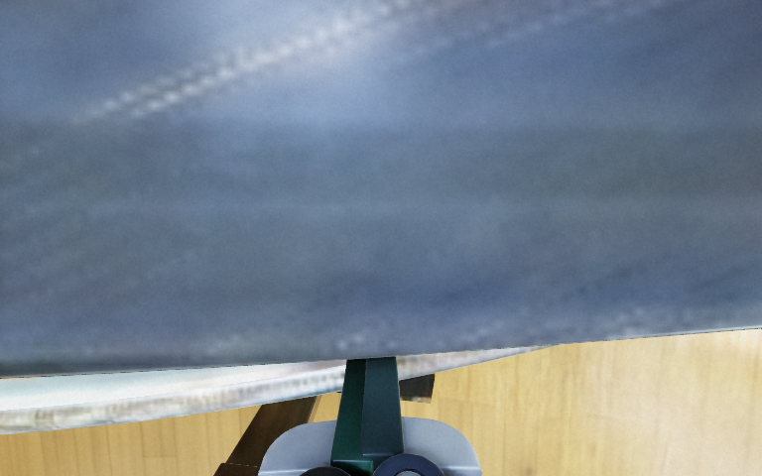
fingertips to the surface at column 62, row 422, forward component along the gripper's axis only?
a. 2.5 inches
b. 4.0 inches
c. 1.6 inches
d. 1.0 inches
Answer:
d
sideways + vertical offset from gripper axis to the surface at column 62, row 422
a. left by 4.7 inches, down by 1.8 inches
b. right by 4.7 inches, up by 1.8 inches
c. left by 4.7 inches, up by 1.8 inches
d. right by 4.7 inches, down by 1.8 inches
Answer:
a
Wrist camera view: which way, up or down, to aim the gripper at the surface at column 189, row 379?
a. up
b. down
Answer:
b
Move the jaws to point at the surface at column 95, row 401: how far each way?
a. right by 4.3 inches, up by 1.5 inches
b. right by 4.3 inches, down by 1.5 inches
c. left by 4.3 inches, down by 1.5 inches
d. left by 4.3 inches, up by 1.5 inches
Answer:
c
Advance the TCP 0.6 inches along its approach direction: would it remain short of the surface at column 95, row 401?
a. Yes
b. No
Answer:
a
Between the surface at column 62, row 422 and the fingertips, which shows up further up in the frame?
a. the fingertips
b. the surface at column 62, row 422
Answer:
a
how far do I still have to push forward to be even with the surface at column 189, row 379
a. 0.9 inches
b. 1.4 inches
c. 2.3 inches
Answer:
b
